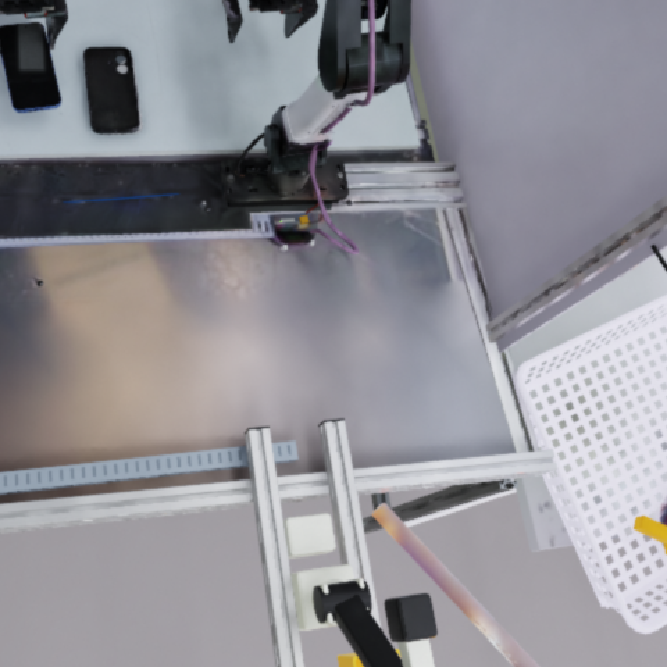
1. Report the depth value at the black phone case at column 104, row 99.
around 1.32 metres
2. What's the camera depth reading for the spot at pixel column 188, row 385?
around 1.23 metres
3. What's the camera's distance to the spot at pixel column 295, row 166?
around 1.27 metres
4. How far away from the viewer does the spot at pixel column 243, row 280 sit?
around 1.30 metres
5. In this picture, how far from the camera is the spot at pixel column 378, row 359?
around 1.32 metres
6. The spot at pixel column 495, row 435 is how far from the camera?
around 1.34 metres
